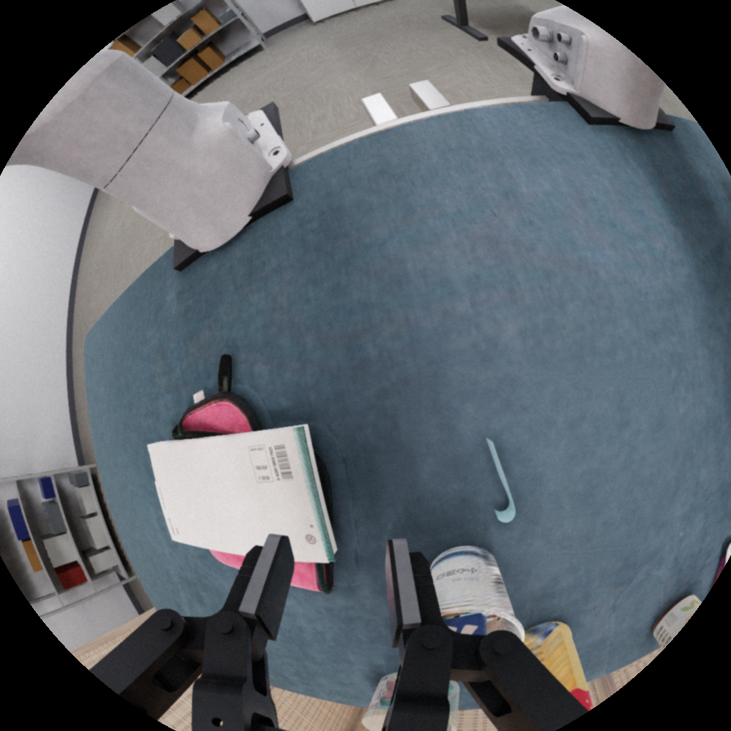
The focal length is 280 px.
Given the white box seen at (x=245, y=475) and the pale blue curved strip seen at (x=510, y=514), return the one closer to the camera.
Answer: the pale blue curved strip
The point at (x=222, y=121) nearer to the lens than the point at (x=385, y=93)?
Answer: yes
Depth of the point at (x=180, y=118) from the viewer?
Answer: 0.130 metres
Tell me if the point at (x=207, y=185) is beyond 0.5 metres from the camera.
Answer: no
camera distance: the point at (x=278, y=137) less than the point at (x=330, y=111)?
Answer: yes
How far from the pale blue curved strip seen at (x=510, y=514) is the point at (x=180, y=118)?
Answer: 0.396 metres
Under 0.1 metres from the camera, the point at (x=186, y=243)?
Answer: no
